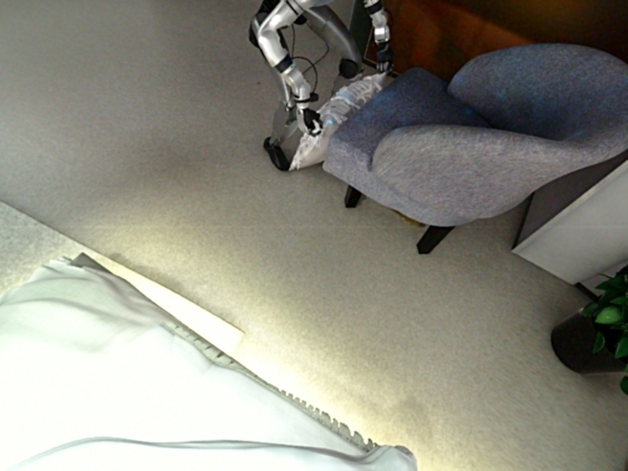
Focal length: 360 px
Prompt: How far does the camera sit from the grey sofa chair located at (445, 161) in m?
Response: The grey sofa chair located at (445, 161) sits about 1.00 m away.

Prompt: How far does the camera sit from point (539, 450) in m?
Response: Point (539, 450) sits about 1.23 m away.

Prompt: How far does the camera sit from point (389, 96) in m?
Response: Point (389, 96) sits about 1.42 m away.

Prompt: How far does the camera sit from point (232, 446) in m?
Response: Point (232, 446) sits about 0.72 m away.

Prompt: How far does the camera sit from point (326, 210) in m?
Response: Point (326, 210) sits about 1.62 m away.

Prompt: How far does the camera sit from point (583, 271) in m?
Response: Point (583, 271) sits about 1.52 m away.

Prompt: Let me know the depth of point (343, 342). Measure in m.
Response: Depth: 1.33 m.

